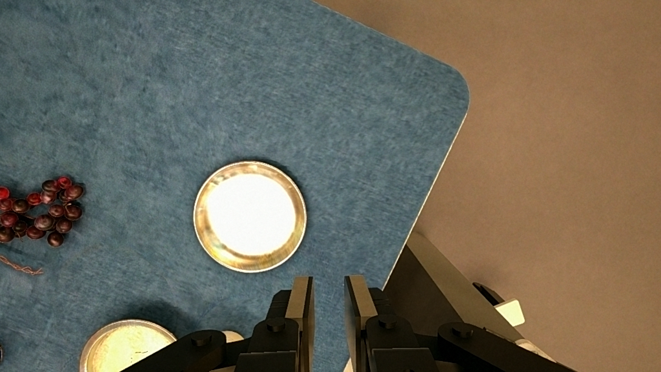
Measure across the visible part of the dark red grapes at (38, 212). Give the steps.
True size ≈ 9.4 cm
Edges: (4, 212), (82, 212)
Size in the image = 82 − 4 = 78 px
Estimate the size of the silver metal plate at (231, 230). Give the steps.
True size ≈ 13.9 cm
Edges: (193, 216), (306, 216)
Size in the image = 306 − 193 = 113 px
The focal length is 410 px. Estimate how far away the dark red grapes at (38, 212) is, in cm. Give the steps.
Depth = focal length × true size ÷ size in the image = 410 × 9.4 ÷ 78 = 49.4 cm
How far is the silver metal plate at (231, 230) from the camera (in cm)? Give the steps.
Depth = focal length × true size ÷ size in the image = 410 × 13.9 ÷ 113 = 50.4 cm
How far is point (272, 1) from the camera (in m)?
0.480
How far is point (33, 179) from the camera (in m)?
0.503
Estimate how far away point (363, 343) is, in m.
0.112
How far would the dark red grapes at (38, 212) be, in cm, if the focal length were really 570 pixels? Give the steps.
Depth = focal length × true size ÷ size in the image = 570 × 9.4 ÷ 78 = 68.7 cm
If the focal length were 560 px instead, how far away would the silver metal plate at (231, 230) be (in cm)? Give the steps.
Depth = focal length × true size ÷ size in the image = 560 × 13.9 ÷ 113 = 68.9 cm
